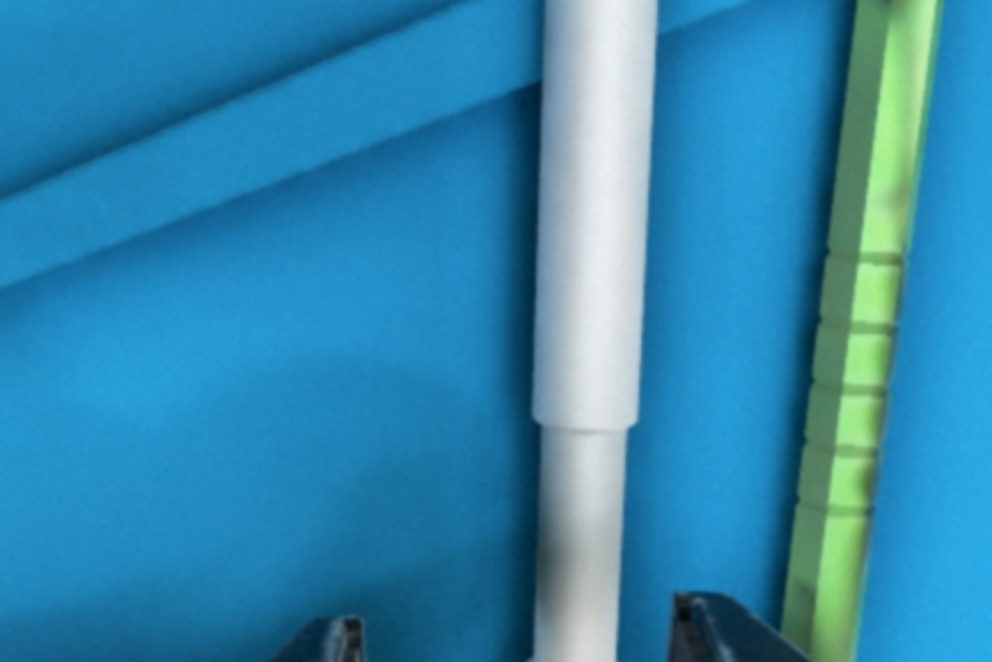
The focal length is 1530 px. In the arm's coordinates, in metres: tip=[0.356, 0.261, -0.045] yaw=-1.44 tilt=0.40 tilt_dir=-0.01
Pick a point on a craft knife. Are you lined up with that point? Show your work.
Craft knife: at (601, 221)
Going straight down, the gripper lands at: (478, 500)
Error right in the picture: about 0.008 m
Error up in the picture: about 0.024 m
Picture right, in the arm's axes = (cos(yaw), sin(yaw)) = (cos(-1.44), sin(-1.44)) = (0.130, -0.991)
Picture up, in the arm's axes = (-sin(yaw), cos(yaw)) = (0.991, 0.130)
Move = error right * picture right + error up * picture up = 0.008 * (0.130, -0.991) + 0.024 * (0.991, 0.130) = (0.025, -0.005) m
New position = tip + move = (0.356, 0.261) + (0.025, -0.005) = (0.381, 0.256) m
Distance to move = sqrt(0.025^2 + (-0.005)^2) = 0.025 m
Lined up (within 0.02 m)? 0.025 >= 0.02, so no
